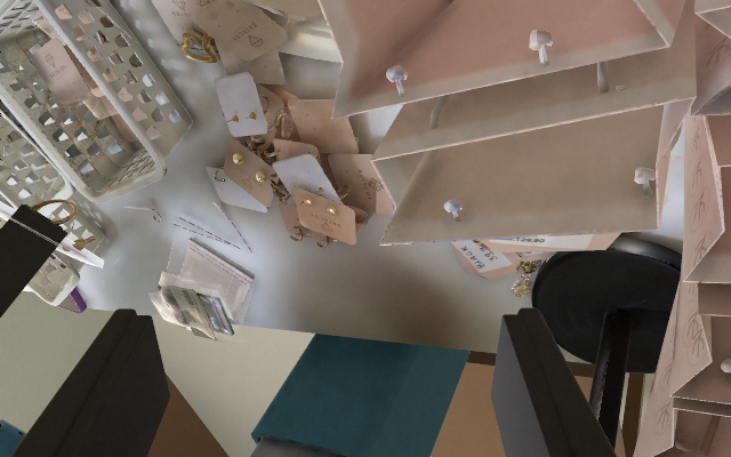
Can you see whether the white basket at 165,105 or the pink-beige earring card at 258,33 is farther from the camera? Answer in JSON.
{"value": "white basket"}

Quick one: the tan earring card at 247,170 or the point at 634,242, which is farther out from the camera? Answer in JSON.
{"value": "tan earring card at 247,170"}

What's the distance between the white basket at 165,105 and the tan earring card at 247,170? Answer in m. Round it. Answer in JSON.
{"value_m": 0.08}

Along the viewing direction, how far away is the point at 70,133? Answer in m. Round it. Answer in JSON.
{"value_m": 0.48}

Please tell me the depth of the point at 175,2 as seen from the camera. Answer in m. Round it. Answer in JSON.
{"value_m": 0.37}

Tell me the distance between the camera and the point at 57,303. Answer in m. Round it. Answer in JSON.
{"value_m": 0.66}

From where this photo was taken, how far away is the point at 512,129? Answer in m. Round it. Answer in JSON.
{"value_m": 0.18}

